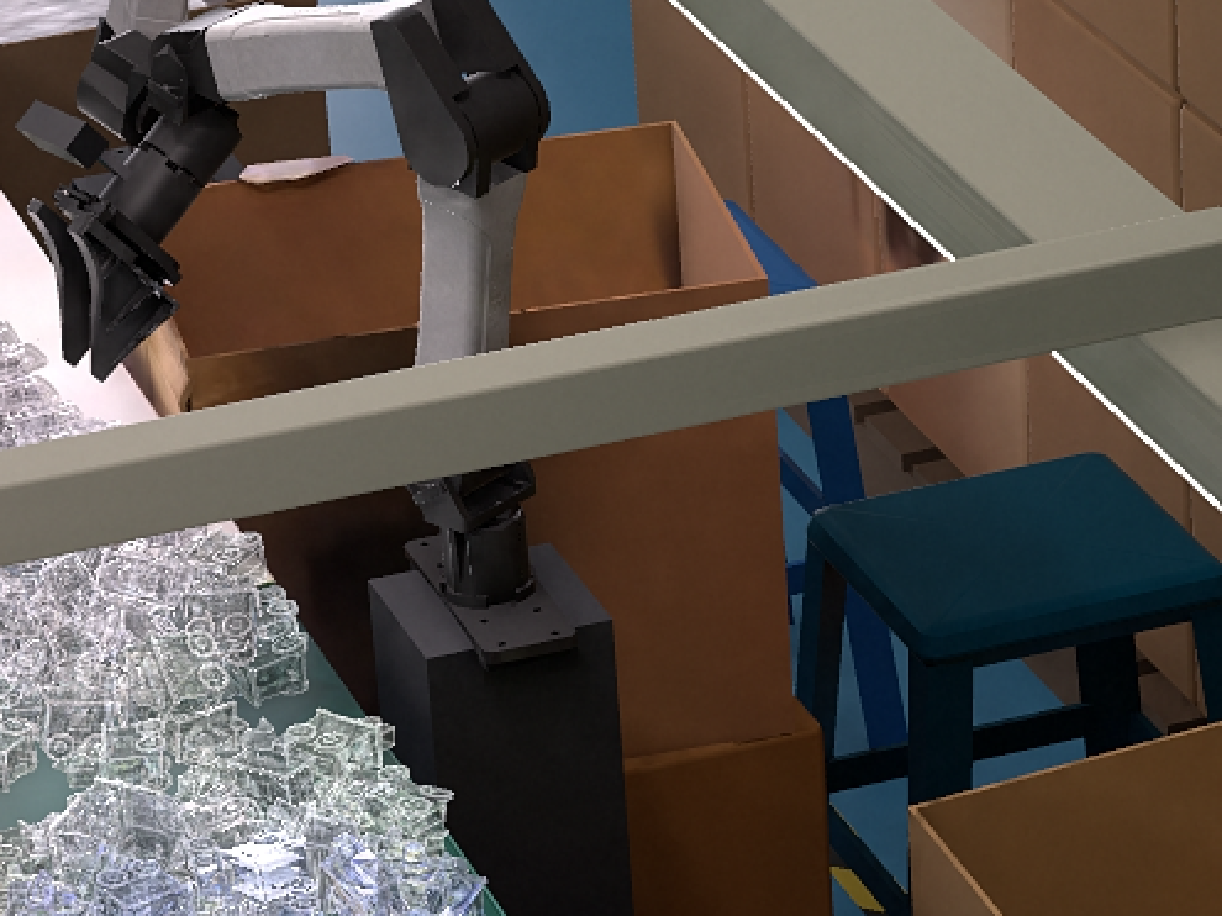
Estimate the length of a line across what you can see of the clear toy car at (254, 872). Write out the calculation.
True span ≈ 7.3 cm
Edges: (197, 894), (306, 854)
Span in the image = √((306 - 197)² + (894 - 854)²) = 116 px
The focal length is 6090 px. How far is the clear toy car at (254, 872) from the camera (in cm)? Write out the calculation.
Depth = focal length × true span / span in the image = 6090 × 7.3 / 116 = 383.2 cm
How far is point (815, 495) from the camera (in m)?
5.736
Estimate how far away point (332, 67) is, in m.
4.271
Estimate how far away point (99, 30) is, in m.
5.102
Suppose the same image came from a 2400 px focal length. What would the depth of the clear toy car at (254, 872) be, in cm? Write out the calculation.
Depth = focal length × true span / span in the image = 2400 × 7.3 / 116 = 151.0 cm
